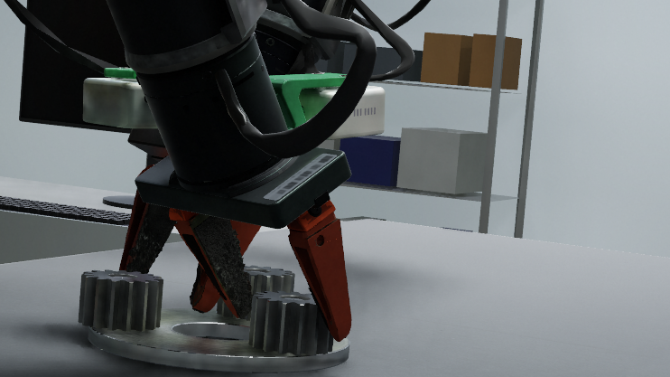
Prompt: What depth does the camera see the surface at (284, 126) at? Tell me briefly.
Response: Around 0.760 metres.

Prompt: What depth does the camera see the silver planetary gear at (103, 296) at? Tell me briefly.
Response: Around 0.812 metres.

Prompt: What depth does the camera see the surface at (174, 30) at? Tell me briefly.
Response: Around 0.710 metres.

Prompt: What depth does the camera see the surface at (99, 315) at? Tell me briefly.
Response: Around 0.812 metres.

Prompt: What depth does the camera see the surface at (493, 259) at? Tell me briefly.
Response: Around 1.357 metres.

Prompt: What depth does the camera see the surface at (576, 364) at? Tell me briefly.
Response: Around 0.880 metres.

Prompt: How far off is the surface at (23, 268) from whoever took this picture? Tell me briefly.
Response: 1.069 metres or so.

Prompt: What is the depth value of the surface at (585, 300)? Tell me briefly.
Response: Depth: 1.144 metres.

